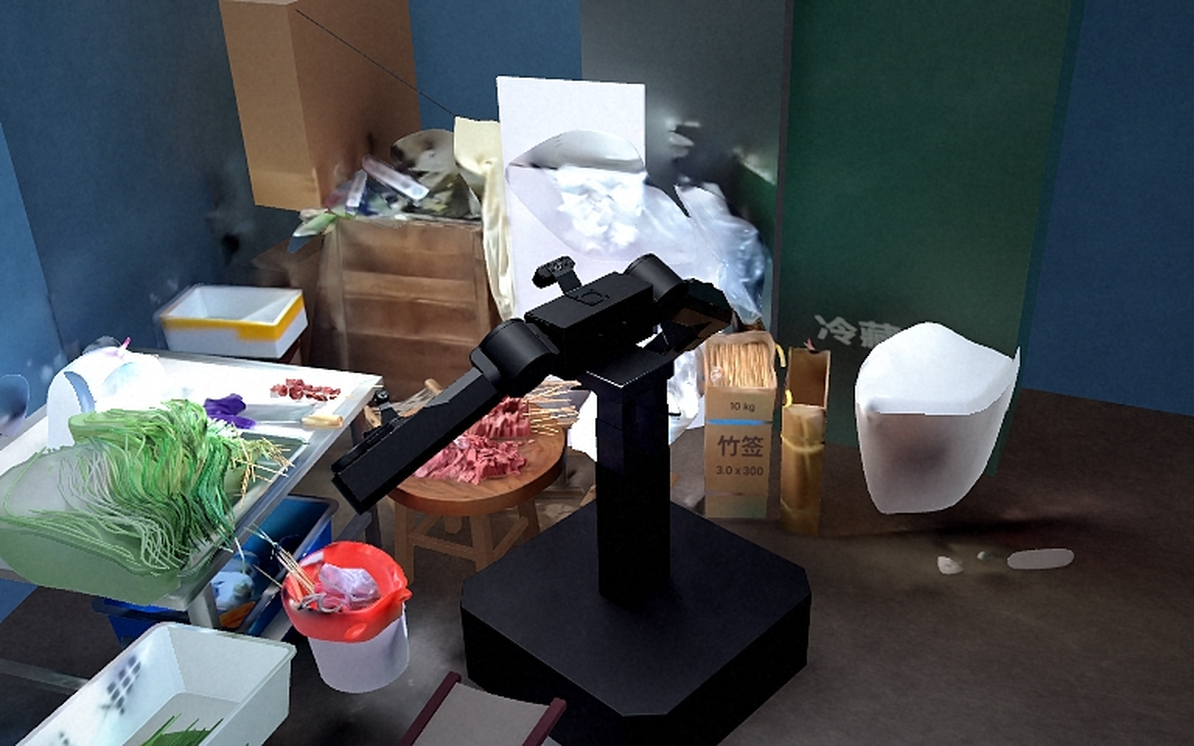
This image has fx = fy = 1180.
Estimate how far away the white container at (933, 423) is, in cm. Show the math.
Actual size ≈ 51.9 cm
Edges: (899, 512), (950, 329)
Apparent size = sqrt((950 - 899)^2 + (512 - 329)^2) = 190 px
Depth = focal length * actual size / apparent size = 1180 * 51.9 / 190 = 322.3 cm
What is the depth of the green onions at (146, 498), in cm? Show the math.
Actual size ≈ 43.0 cm
Edges: (6, 471), (234, 516)
Apparent size = sqrt((234 - 6)^2 + (516 - 471)^2) = 232 px
Depth = focal length * actual size / apparent size = 1180 * 43.0 / 232 = 218.7 cm
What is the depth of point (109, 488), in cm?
230.0
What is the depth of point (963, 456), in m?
3.13
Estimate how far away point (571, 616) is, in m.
2.55
